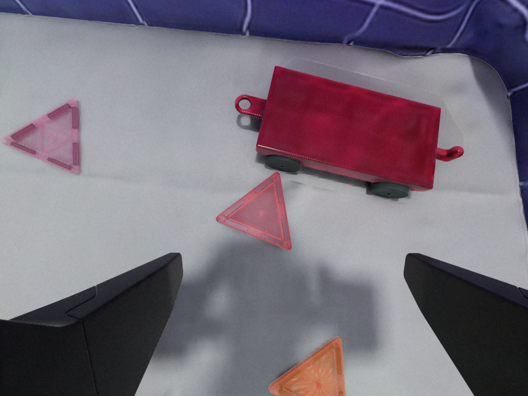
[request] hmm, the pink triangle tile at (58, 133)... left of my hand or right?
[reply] left
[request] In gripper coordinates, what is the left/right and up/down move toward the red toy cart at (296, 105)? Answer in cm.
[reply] 1.4 to the right, 6.8 up
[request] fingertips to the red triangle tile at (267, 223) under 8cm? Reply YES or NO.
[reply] NO
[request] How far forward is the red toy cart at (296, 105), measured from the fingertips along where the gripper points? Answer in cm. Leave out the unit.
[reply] 14.8
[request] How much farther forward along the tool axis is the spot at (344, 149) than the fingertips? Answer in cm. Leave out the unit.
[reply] 13.6
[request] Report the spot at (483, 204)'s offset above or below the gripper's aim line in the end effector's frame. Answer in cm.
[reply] 2.6 down
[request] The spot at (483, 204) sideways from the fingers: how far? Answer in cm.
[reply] 20.6 to the right
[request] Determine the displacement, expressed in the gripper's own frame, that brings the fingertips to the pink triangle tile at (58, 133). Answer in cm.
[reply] 19.5 to the left, 4.5 up, 15.3 forward
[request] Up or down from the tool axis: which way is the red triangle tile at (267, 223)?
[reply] down
